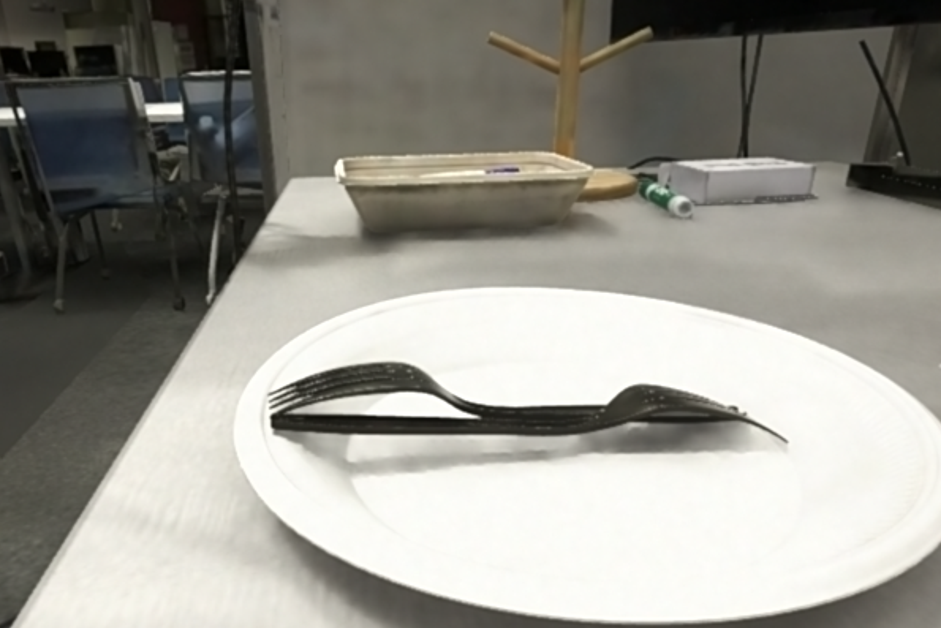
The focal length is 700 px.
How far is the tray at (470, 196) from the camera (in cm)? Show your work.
Actual size ≈ 19.9 cm
Edges: (348, 195), (583, 188)
Size in pixels = sqrt((583 - 348)^2 + (195 - 188)^2) = 235 px
Depth = focal length * actual size / size in pixels = 700 * 19.9 / 235 = 59.3 cm
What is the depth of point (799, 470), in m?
0.23
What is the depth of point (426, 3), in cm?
137.5
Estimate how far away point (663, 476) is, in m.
0.23
